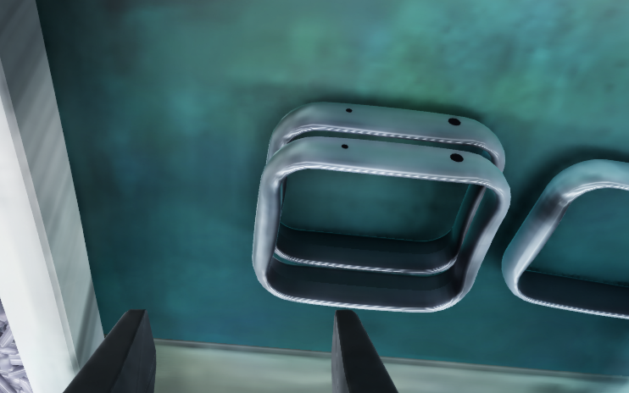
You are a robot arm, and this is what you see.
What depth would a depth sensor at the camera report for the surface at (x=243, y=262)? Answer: 15.3 centimetres
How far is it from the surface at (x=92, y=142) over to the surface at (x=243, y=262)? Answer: 4.6 centimetres
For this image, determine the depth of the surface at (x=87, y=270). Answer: 15.0 centimetres
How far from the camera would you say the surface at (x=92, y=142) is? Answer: 12.9 centimetres
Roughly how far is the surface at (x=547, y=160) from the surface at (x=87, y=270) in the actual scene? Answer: 10.6 centimetres
